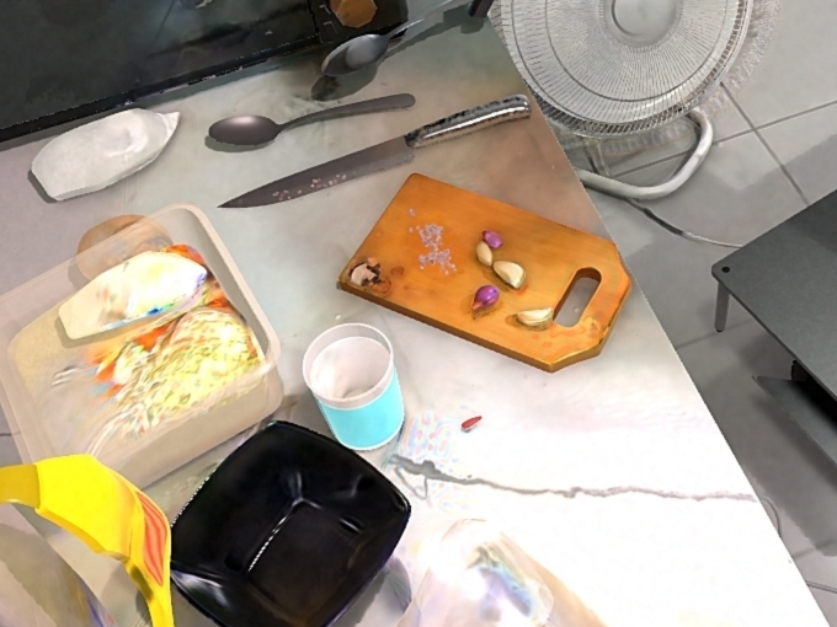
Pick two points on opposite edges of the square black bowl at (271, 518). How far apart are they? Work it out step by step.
Actual size ≈ 14.4 cm
Endpoints: (212, 622), (354, 452)
Apparent size = √((354 − 212)² + (622 − 452)²) = 222 px
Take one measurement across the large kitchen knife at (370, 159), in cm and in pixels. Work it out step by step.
Actual size ≈ 28.7 cm
Endpoints: (242, 207), (529, 101)
Apparent size = √((529 − 242)² + (207 − 101)²) = 306 px
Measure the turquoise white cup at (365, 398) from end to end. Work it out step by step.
Actual size ≈ 10.0 cm
Endpoints: (330, 328), (387, 441)
Apparent size = √((387 − 330)² + (441 − 328)²) = 127 px
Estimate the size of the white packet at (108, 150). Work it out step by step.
Actual size ≈ 13.9 cm
Endpoints: (37, 179), (177, 123)
Apparent size = √((177 − 37)² + (179 − 123)²) = 151 px
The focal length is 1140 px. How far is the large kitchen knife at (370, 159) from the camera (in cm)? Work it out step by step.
Distance from the camera = focal length × actual size / apparent size = 1140 × 28.7 / 306 = 106.9 cm
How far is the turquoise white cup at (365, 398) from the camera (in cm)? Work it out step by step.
Distance from the camera = focal length × actual size / apparent size = 1140 × 10.0 / 127 = 89.8 cm
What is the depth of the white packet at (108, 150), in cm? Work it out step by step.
Distance from the camera = focal length × actual size / apparent size = 1140 × 13.9 / 151 = 104.9 cm
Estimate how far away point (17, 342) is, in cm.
93.6
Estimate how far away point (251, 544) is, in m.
0.830
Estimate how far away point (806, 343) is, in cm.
164.7
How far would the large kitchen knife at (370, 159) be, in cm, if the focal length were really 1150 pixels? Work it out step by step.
Distance from the camera = focal length × actual size / apparent size = 1150 × 28.7 / 306 = 107.9 cm
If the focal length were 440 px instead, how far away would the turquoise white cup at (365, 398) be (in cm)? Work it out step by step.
Distance from the camera = focal length × actual size / apparent size = 440 × 10.0 / 127 = 34.6 cm
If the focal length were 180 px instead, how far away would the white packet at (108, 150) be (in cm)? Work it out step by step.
Distance from the camera = focal length × actual size / apparent size = 180 × 13.9 / 151 = 16.6 cm
